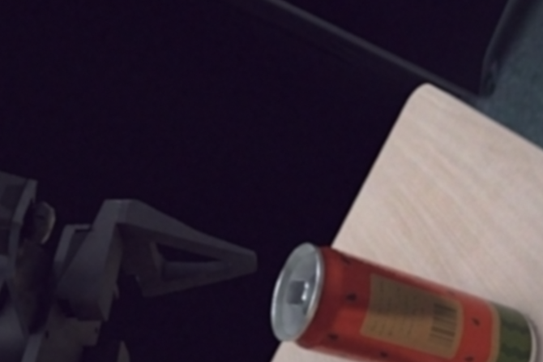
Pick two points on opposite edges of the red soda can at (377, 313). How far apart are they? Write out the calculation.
Actual size ≈ 15.1 cm
Edge pixels: (276, 288), (535, 353)
Size in pixels = sqrt((535 - 276)^2 + (353 - 288)^2) = 267 px
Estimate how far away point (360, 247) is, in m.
0.579
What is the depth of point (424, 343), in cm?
30.9
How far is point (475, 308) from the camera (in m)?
0.328
